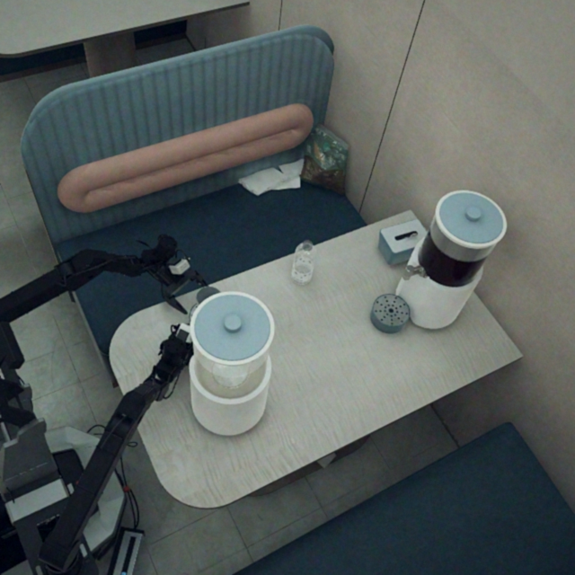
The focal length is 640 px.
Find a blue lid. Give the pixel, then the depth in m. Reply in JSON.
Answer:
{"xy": [474, 217], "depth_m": 1.690}

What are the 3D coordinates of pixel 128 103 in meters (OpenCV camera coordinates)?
(-0.520, -0.599, 2.101)

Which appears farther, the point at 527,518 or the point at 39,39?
the point at 39,39

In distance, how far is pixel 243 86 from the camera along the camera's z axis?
2.287m

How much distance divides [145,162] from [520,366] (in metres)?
1.444

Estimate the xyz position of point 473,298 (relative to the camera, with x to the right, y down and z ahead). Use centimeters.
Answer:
(60.8, 3.7, 211.3)

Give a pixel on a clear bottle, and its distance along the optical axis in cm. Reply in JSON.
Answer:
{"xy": [305, 270], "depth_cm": 200.4}

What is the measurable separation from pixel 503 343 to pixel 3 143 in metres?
2.604

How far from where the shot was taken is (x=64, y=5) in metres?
2.731

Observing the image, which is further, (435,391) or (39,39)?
(39,39)

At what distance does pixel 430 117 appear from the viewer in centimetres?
201.9

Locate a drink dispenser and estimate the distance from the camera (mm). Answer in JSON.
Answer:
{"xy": [235, 389], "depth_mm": 1546}

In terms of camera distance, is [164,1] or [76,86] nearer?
[76,86]

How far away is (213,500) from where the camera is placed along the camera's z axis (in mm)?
1683

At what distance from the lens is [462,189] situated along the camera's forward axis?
78.91 inches

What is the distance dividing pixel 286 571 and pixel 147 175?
1425 millimetres

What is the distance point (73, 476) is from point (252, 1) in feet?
6.926

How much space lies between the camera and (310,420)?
1.830m

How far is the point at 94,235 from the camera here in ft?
8.145

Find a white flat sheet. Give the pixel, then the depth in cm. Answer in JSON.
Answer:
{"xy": [289, 174], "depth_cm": 273.0}

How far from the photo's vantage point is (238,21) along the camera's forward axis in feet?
10.097
